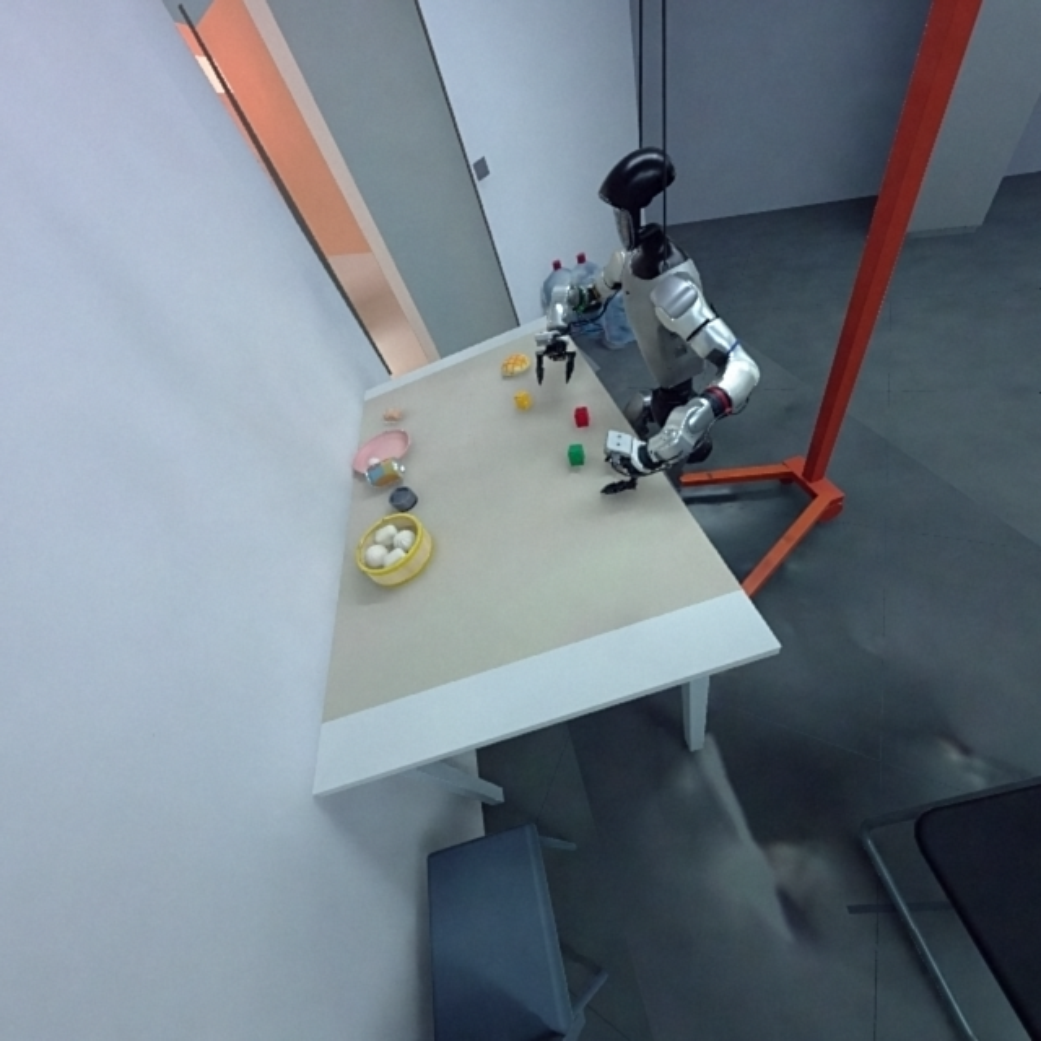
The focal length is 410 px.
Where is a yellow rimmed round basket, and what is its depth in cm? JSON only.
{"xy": [400, 576], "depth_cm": 90.9}
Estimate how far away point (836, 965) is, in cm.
91.1
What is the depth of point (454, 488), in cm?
108.6
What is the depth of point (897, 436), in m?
1.69
